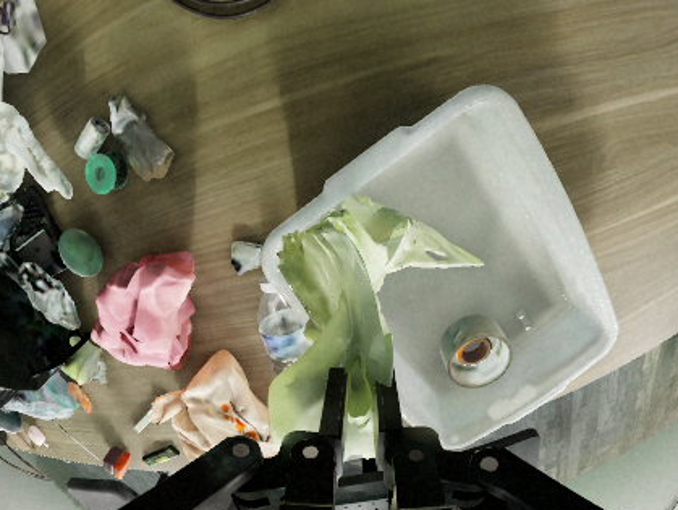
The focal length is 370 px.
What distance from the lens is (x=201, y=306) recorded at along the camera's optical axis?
451 mm

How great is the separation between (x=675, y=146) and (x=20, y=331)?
0.98 m

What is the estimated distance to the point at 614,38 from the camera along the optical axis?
1.001 ft

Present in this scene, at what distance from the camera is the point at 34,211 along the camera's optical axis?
0.40 meters

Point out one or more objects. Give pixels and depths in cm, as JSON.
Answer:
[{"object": "pink cloth", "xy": [130, 321], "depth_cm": 34.8}, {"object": "pale yellow-green cloth", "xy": [317, 272], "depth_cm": 15.6}]

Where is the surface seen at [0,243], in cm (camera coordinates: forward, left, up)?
(36.2, 48.0, -0.5)

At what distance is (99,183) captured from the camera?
36.6cm

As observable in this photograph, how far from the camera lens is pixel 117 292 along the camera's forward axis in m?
0.31

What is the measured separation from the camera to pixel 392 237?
0.23m

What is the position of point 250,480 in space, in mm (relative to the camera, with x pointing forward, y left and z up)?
(85, 24, -62)

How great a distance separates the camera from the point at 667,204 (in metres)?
0.38

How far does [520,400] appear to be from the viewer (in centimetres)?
39.0

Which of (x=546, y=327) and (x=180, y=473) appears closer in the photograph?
(x=180, y=473)

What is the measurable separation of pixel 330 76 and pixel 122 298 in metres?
0.31

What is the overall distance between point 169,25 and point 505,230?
46.3cm

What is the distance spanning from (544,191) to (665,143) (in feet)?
0.94

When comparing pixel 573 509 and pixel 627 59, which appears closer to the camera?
pixel 573 509
